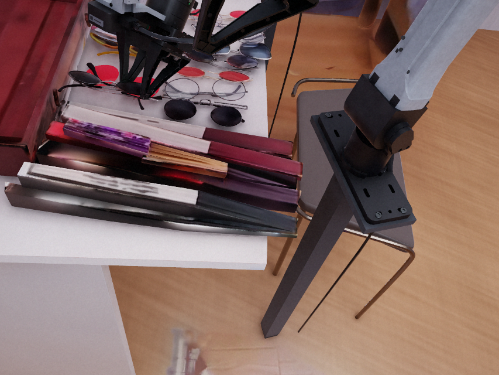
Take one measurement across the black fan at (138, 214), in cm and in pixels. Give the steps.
Actual size: about 33.9 cm
Opposite edges: (5, 193), (283, 237)
Size in the image = sqrt((283 - 5)^2 + (237 - 193)^2) = 281 px
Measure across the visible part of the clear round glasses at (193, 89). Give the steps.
Actual size: about 12.8 cm
Opposite edges: (164, 89), (245, 89)
Size in the image = 245 - 164 = 81 px
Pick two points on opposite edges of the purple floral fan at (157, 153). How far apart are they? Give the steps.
Actual size: about 20.3 cm
Opposite edges: (65, 123), (225, 176)
Size in the image = sqrt((225 - 65)^2 + (176 - 123)^2) = 169 px
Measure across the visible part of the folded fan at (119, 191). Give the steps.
Actual size: about 34.2 cm
Opposite edges: (16, 174), (297, 221)
Size in the image = sqrt((297 - 16)^2 + (221 - 174)^2) = 285 px
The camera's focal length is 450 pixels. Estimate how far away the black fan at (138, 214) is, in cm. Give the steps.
Depth = focal length * actual size / size in the image = 450 * 33.9 / 281 = 54.3 cm
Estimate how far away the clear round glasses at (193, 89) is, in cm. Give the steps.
Depth = focal length * actual size / size in the image = 450 * 12.8 / 81 = 71.1 cm
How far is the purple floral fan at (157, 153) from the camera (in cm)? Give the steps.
Depth = focal length * actual size / size in the image = 450 * 20.3 / 169 = 54.1 cm
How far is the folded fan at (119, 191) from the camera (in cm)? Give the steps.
Depth = focal length * actual size / size in the image = 450 * 34.2 / 285 = 54.0 cm
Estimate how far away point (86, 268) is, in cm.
56.3
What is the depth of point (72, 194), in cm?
54.4
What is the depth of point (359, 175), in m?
0.632
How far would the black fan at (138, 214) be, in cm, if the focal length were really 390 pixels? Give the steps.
Depth = focal length * actual size / size in the image = 390 * 33.9 / 281 = 47.0 cm
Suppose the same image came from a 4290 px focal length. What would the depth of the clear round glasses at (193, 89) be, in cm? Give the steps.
Depth = focal length * actual size / size in the image = 4290 * 12.8 / 81 = 677.9 cm
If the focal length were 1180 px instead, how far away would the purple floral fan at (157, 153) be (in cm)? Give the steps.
Depth = focal length * actual size / size in the image = 1180 * 20.3 / 169 = 141.7 cm
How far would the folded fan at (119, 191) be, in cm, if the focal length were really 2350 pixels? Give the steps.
Depth = focal length * actual size / size in the image = 2350 * 34.2 / 285 = 282.0 cm
